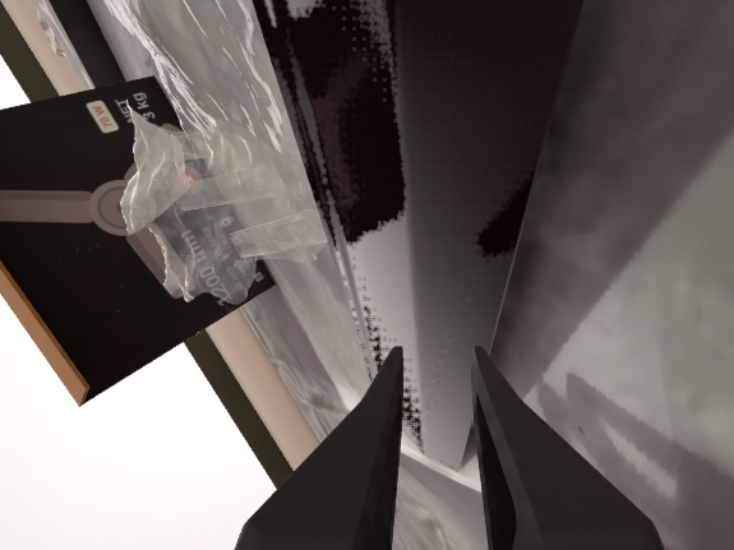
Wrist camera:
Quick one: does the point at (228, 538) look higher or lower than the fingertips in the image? In the image, the point at (228, 538) appears lower than the fingertips.
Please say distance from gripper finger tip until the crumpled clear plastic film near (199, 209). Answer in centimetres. Distance from the fingertips to the crumpled clear plastic film near (199, 209): 19.9 cm.
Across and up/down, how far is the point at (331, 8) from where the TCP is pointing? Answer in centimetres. In its own frame, the gripper should go toward the point at (331, 8) by 2.7 cm left and 10.2 cm up.
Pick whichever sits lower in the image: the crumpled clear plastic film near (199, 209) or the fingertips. In the image, the fingertips appear lower than the crumpled clear plastic film near (199, 209).
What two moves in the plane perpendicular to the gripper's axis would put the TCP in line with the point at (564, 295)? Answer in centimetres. Pointing the fingers straight at the point at (564, 295) calls for a shift of 5.0 cm right and 0.3 cm up.
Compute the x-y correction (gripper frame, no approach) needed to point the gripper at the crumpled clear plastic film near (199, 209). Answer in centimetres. To line the gripper up with the crumpled clear plastic film near (199, 209) in its own frame, it should move 14.3 cm left and 1.6 cm down.
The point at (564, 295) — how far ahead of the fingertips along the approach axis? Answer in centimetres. The forward distance from the fingertips along the gripper's pointing direction to the point at (564, 295) is 3.0 cm.
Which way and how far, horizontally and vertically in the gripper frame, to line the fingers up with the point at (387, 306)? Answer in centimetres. The in-plane displacement from the gripper axis to the point at (387, 306) amounts to 2.3 cm left and 3.0 cm down.
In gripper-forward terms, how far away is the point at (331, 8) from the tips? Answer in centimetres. Moving straight along its axis, the tool tip reaches the level of the point at (331, 8) after 1.8 cm.
